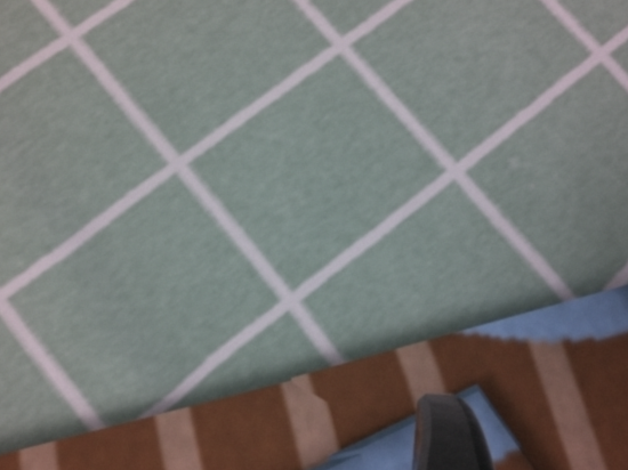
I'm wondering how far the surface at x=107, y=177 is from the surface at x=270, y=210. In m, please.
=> approximately 0.036m
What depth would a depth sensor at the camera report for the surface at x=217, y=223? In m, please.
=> approximately 0.174m
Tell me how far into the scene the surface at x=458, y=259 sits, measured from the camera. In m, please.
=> approximately 0.177m
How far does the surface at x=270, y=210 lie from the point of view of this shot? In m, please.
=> approximately 0.176m
